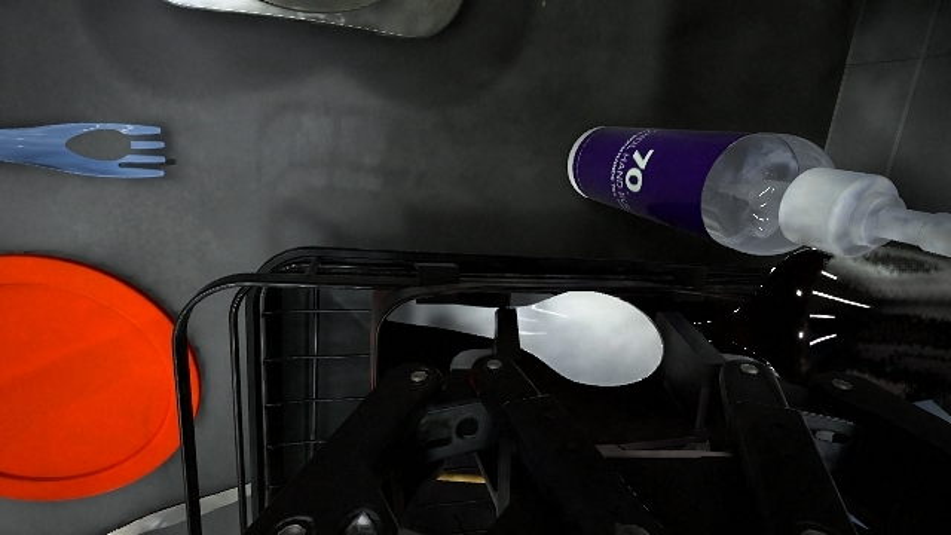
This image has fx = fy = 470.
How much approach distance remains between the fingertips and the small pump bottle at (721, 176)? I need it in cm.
Around 3.1 cm to go.
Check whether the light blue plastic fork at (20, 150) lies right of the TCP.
Nope
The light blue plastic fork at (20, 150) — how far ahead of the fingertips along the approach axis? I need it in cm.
Something like 7.7 cm.
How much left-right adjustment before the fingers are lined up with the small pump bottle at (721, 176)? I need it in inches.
It comes to 2.2 in to the right.
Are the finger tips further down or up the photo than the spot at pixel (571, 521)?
The finger tips are further up in the photo.
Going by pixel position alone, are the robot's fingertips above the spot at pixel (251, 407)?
Yep.
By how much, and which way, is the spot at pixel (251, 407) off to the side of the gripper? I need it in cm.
Roughly 15.9 cm to the left.
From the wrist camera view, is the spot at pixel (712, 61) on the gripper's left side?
Nope
